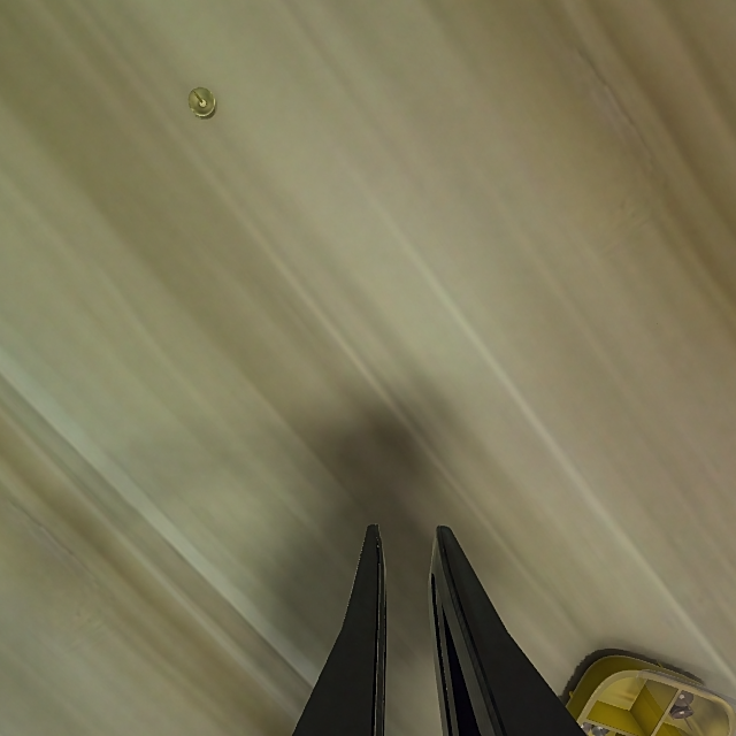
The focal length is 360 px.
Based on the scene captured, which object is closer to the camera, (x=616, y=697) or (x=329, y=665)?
(x=329, y=665)

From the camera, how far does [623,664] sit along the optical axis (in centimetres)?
17.2

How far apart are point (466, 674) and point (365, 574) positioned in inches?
1.13

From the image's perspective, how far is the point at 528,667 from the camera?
2.70 inches

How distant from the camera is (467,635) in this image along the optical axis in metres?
0.07

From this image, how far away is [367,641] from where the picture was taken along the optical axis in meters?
0.07

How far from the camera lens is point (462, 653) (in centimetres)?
7.5

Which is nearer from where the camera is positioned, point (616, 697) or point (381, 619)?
point (381, 619)

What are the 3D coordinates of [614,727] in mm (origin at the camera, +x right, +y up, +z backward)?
(117, -170, -173)

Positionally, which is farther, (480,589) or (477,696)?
(480,589)

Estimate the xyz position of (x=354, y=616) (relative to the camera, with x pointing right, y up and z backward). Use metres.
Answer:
(-0.003, -0.054, -0.079)

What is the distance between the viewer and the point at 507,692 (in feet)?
0.21

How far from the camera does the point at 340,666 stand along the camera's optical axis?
69mm

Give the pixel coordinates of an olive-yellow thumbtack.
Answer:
(204, 106)

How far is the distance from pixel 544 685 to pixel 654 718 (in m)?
0.19

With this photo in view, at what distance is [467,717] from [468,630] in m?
0.03

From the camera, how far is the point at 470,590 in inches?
3.39

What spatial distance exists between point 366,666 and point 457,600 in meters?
0.03
